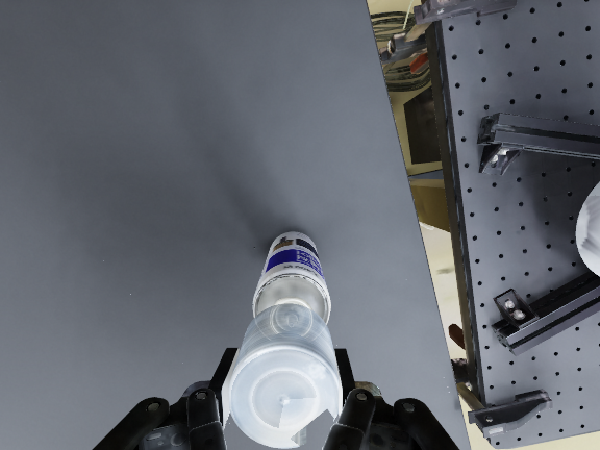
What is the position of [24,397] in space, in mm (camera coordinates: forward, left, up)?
(419, 377, -236)

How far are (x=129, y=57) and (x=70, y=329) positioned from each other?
1.156 ft

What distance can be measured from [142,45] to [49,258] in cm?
28.7

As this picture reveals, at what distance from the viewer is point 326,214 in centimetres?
38.4

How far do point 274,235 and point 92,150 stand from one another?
0.794 ft

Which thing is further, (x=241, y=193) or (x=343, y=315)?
(x=343, y=315)

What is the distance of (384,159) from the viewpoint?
14.72 inches

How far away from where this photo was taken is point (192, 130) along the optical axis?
1.199 ft

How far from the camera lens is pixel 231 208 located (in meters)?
0.38

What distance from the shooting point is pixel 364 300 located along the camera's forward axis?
15.87 inches

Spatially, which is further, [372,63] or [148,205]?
[148,205]

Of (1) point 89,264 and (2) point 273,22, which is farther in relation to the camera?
(1) point 89,264

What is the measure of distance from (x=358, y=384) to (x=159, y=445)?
90 millimetres

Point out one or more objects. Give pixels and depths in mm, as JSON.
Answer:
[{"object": "clear plastic lid", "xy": [263, 407], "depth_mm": 154}]

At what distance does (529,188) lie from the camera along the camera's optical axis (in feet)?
1.19

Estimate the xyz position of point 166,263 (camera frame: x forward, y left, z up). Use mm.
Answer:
(391, 172, -49)

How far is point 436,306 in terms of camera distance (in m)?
0.41

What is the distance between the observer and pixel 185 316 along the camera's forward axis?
15.87 inches
